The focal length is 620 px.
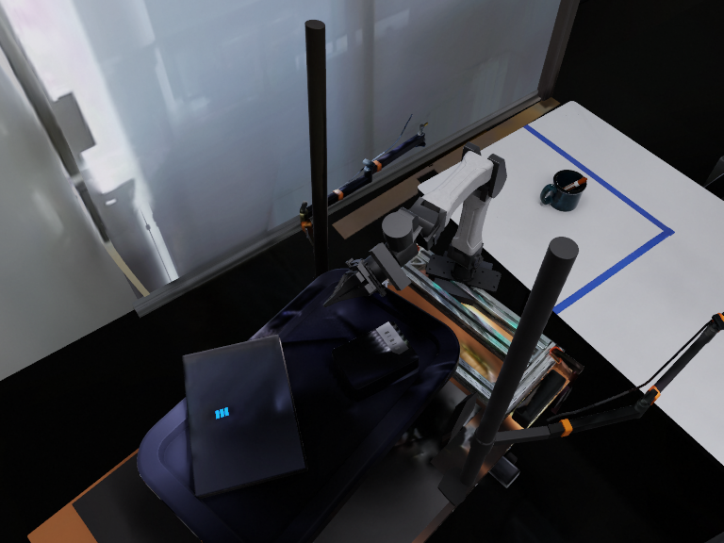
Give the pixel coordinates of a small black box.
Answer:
[366,358]

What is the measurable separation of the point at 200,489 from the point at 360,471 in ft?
0.994

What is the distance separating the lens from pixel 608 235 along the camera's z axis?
191.7 cm

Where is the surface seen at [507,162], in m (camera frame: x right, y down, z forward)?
(0.499, -0.373, 2.115)

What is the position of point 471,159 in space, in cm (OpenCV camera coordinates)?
(23.4, -23.8, 131.4)

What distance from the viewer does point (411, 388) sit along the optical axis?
1.283 m

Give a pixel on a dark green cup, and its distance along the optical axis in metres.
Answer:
[568, 204], 1.942 metres

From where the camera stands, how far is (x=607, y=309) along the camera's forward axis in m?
1.751

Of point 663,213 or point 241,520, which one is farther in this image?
point 663,213

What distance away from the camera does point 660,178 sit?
2.066 m

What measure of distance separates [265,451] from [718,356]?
1239 mm

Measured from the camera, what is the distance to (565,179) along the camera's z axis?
6.502 feet

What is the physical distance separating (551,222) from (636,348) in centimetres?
48.0

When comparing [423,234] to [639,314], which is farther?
[639,314]

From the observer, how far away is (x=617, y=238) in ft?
6.268

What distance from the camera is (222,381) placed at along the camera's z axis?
4.245 ft

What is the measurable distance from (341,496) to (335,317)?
16.67 inches

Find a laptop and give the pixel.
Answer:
(251, 430)

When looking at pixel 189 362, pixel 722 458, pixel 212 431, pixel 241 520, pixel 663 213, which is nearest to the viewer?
pixel 241 520

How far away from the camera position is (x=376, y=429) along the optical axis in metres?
1.230
